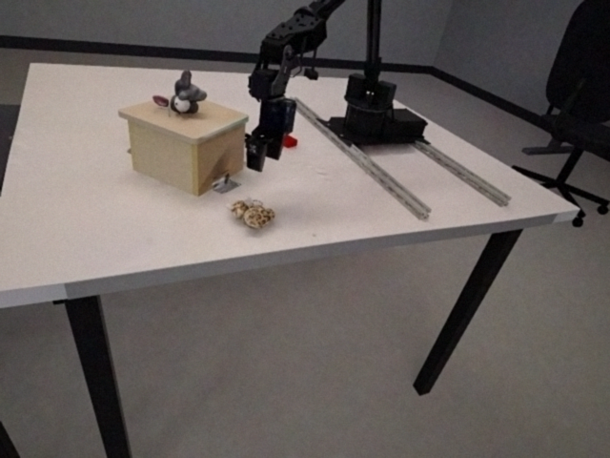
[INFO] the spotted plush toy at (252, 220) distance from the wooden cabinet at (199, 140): 144 millimeters
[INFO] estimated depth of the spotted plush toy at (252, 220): 567 millimeters
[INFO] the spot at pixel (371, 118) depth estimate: 889 millimeters
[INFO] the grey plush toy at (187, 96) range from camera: 614 millimeters
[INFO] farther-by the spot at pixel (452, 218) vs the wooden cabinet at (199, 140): 127 millimeters
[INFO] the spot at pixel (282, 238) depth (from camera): 587 millimeters
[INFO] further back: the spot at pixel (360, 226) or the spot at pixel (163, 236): the spot at pixel (360, 226)
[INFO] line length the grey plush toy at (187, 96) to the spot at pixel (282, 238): 266 millimeters
